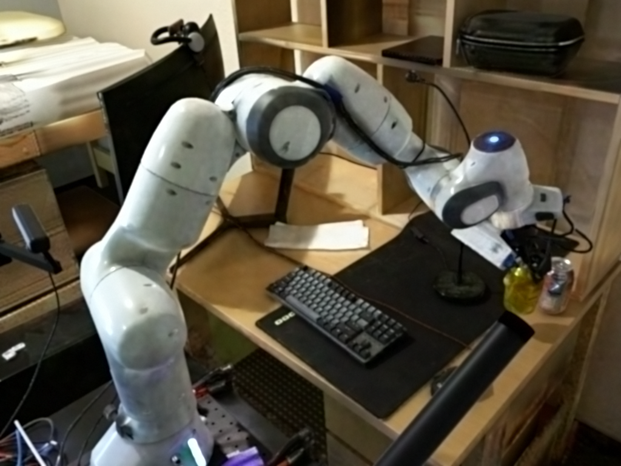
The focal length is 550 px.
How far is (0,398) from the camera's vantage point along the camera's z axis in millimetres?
1630

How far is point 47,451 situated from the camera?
3.420 feet

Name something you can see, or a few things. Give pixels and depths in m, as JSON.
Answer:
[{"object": "black zipped case", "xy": [493, 49], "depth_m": 1.187}, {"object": "flat dark slab", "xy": [429, 53], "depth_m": 1.336}, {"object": "white folded paper", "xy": [345, 230], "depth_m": 1.612}]

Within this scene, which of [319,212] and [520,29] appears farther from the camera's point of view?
[319,212]

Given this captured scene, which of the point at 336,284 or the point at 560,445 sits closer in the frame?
the point at 336,284

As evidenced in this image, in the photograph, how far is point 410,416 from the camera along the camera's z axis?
1.031 meters

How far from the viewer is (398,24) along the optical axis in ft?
5.307

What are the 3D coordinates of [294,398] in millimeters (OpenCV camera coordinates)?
(-62, 635, 2091)

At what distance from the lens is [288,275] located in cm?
138.9

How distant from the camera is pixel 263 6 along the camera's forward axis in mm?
1818

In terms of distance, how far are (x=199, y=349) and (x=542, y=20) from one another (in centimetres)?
157.4

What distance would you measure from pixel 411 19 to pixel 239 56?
0.576 metres

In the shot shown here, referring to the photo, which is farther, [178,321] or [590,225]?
[590,225]

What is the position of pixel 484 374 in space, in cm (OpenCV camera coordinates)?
(12.6, 10.2, 39.5)

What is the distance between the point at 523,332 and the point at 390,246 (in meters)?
1.130

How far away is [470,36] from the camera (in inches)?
47.75

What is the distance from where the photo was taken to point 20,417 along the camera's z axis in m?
1.695

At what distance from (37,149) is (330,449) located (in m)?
1.532
